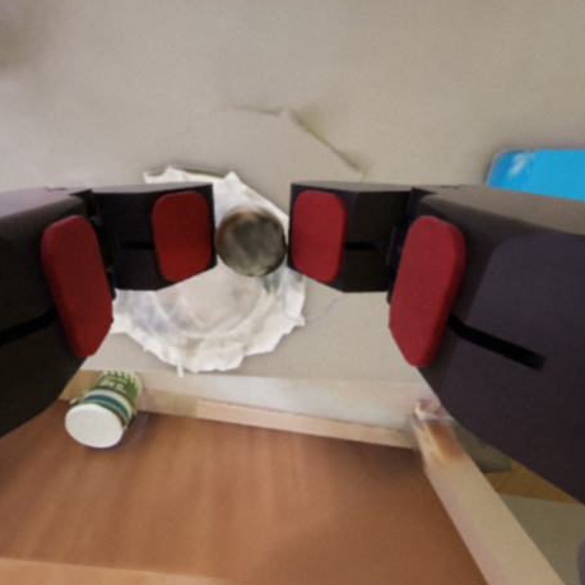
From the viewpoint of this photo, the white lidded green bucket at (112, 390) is 88 centimeters away.
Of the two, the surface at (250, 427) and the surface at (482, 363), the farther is the surface at (250, 427).
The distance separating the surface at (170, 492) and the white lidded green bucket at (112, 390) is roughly 37 centimeters.
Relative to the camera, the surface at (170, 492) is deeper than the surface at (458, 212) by 77 centimeters.
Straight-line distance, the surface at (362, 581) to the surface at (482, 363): 109 centimeters.
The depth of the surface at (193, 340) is 29 centimeters.
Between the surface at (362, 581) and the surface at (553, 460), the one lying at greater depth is the surface at (362, 581).
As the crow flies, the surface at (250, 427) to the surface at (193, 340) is 101 centimeters.
